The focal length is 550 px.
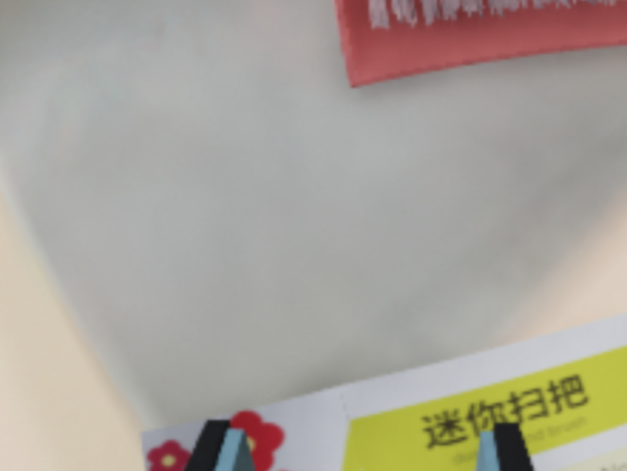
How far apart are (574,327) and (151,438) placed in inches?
3.92

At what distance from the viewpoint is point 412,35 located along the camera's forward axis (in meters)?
0.160

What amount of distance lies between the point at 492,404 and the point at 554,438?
16 mm

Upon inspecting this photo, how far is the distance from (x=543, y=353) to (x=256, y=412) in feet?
0.213

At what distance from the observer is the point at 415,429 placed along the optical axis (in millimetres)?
108

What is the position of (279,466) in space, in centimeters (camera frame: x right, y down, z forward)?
(-0.8, 4.8, 10.8)

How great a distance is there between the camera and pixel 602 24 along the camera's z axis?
15.8cm

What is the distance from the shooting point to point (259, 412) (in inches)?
4.53

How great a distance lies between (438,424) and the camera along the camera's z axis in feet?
0.354

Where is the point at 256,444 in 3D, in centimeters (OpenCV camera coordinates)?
(-1.3, 4.4, 11.2)

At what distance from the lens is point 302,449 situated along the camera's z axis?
109mm

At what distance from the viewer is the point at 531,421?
0.345ft

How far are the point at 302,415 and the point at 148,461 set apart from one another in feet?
0.120

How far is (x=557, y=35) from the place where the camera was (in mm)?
157

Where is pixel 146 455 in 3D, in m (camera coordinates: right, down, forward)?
(-0.039, 0.047, 0.113)

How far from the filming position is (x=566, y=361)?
110 mm

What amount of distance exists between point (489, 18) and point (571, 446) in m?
0.129
